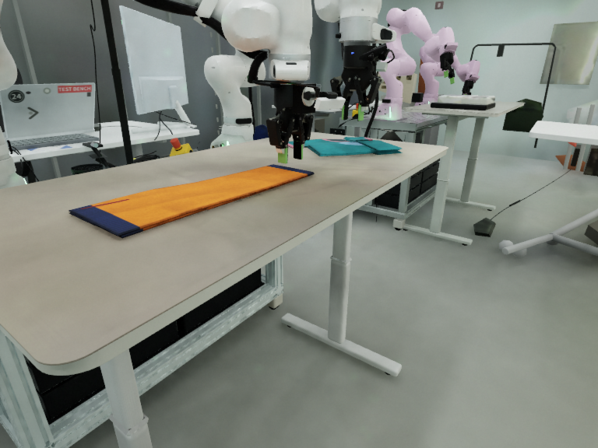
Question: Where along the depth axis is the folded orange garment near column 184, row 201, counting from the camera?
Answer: around 2.1 feet

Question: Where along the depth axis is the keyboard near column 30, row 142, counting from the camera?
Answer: around 4.3 feet

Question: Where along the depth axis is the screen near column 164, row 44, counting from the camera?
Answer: around 5.4 feet

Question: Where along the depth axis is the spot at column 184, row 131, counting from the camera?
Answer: around 5.6 feet

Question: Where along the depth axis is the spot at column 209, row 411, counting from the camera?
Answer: around 4.1 feet

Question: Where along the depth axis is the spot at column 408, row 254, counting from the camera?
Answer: around 7.6 feet

